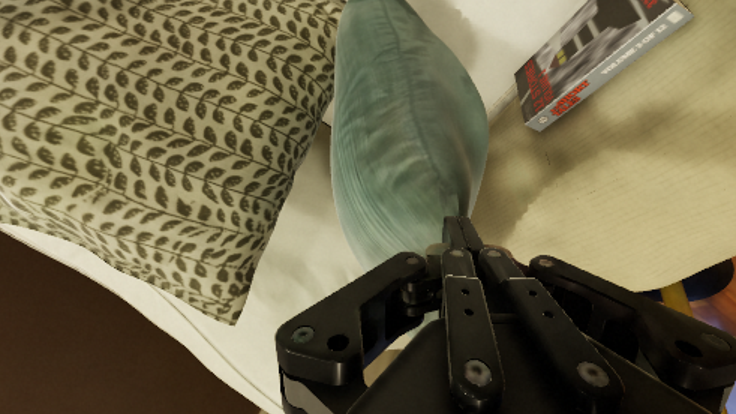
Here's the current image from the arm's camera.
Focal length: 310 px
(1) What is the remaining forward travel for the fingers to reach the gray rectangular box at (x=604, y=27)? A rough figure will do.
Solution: 21 centimetres
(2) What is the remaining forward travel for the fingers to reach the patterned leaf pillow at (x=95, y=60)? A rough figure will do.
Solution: 21 centimetres
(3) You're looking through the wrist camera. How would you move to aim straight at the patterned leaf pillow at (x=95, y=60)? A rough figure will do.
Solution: left 36 centimetres; up 10 centimetres
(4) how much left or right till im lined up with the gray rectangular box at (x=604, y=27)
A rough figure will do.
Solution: right 19 centimetres
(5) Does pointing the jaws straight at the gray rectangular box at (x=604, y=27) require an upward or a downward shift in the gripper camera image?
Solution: up
